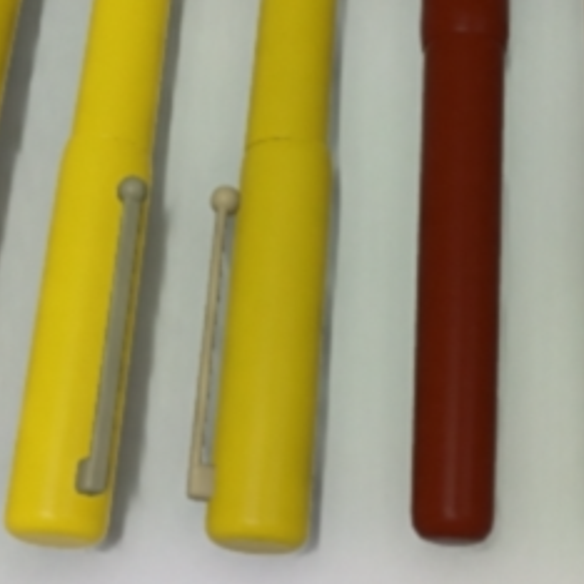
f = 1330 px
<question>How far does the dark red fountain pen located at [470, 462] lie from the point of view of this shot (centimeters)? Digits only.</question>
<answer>18</answer>
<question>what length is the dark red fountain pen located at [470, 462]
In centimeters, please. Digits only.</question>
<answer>8</answer>
